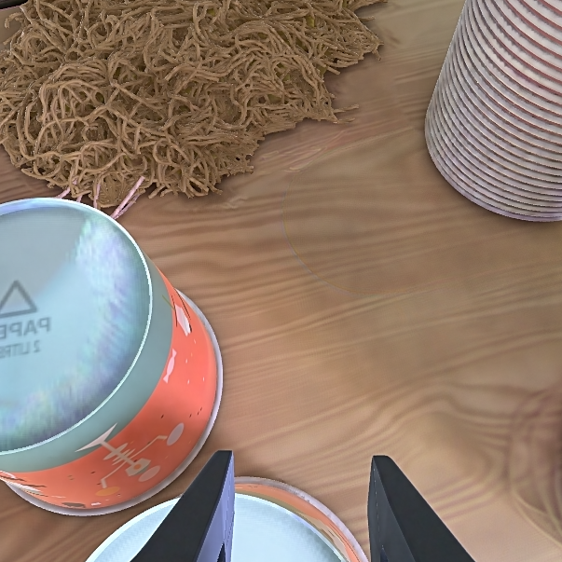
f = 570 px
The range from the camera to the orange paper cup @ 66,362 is 26.9 cm.
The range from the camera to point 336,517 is 35.6 cm.
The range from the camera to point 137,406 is 27.9 cm.
